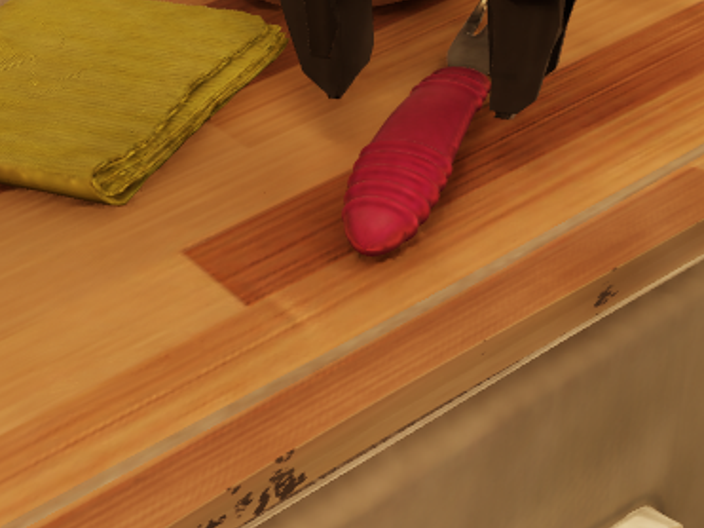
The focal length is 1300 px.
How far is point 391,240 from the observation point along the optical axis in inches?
12.08

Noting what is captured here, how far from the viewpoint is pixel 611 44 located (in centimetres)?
38.9

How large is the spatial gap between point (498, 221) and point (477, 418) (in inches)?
1.91

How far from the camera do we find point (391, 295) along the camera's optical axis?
0.300m

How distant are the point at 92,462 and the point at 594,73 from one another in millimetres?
192

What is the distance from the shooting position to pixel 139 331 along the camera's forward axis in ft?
0.972

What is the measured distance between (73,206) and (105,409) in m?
0.084

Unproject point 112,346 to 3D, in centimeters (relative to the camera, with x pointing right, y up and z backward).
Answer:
(-5.5, -1.9, -29.3)

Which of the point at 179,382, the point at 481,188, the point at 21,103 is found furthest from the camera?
the point at 21,103

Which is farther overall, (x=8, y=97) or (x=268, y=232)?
(x=8, y=97)

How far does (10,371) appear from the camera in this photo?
0.288 meters

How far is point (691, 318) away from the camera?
349 millimetres

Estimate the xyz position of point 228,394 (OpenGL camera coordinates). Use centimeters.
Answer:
(-2.6, -2.8, -27.7)

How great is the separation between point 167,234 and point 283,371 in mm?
64

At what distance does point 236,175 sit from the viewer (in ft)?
1.140

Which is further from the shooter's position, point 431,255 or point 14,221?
point 14,221

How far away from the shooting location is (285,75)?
39.1 centimetres
